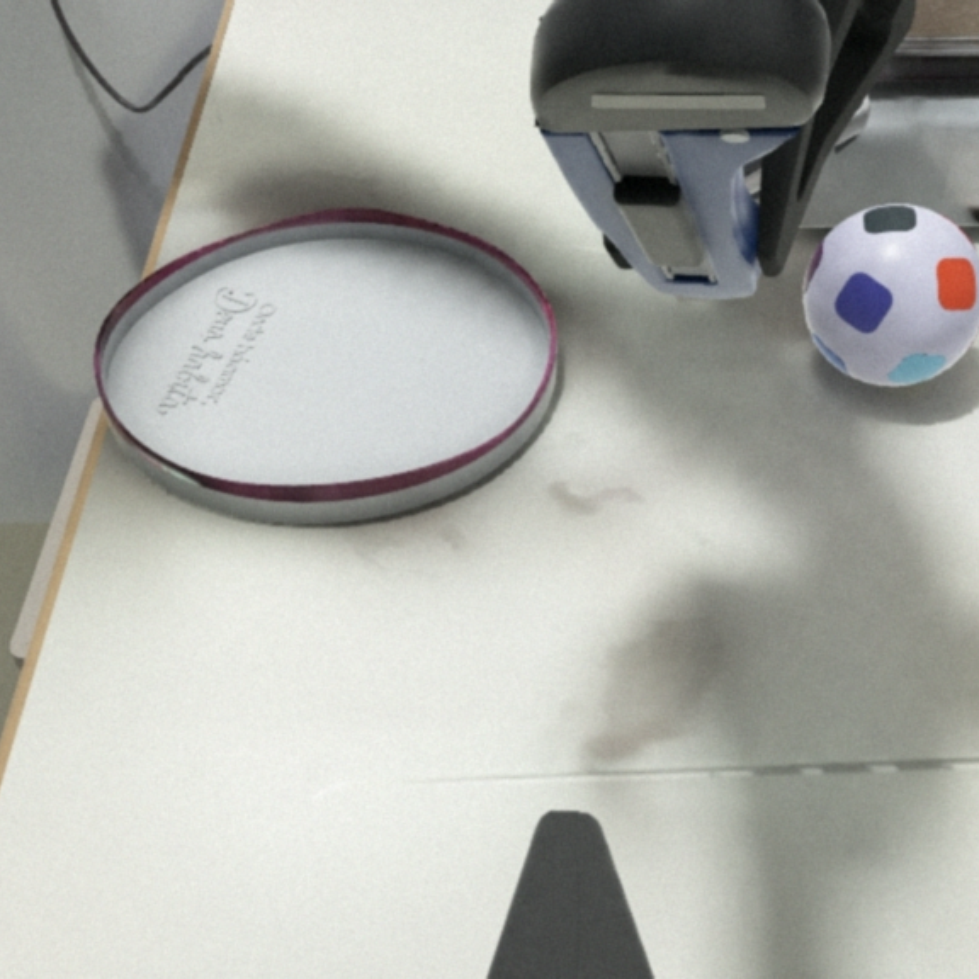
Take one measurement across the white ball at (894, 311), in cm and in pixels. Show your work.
True size ≈ 6.6 cm
Edge pixels: (894, 203), (894, 385)
Size in pixels = 385 − 203 = 182 px
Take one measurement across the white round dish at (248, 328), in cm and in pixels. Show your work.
True size ≈ 17.7 cm
Edge pixels: (111, 431), (550, 306)
Size in pixels = √((550 − 111)² + (431 − 306)²) = 456 px
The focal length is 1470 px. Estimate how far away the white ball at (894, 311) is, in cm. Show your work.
Depth = focal length × true size / size in pixels = 1470 × 6.6 / 182 = 53.3 cm
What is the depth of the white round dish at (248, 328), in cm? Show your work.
Depth = focal length × true size / size in pixels = 1470 × 17.7 / 456 = 57.1 cm
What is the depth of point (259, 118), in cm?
71.2
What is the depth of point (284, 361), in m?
0.570
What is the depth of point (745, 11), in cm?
18.2
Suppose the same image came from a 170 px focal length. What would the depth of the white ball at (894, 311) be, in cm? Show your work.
Depth = focal length × true size / size in pixels = 170 × 6.6 / 182 = 6.2 cm
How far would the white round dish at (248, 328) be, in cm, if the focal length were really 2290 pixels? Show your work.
Depth = focal length × true size / size in pixels = 2290 × 17.7 / 456 = 88.9 cm
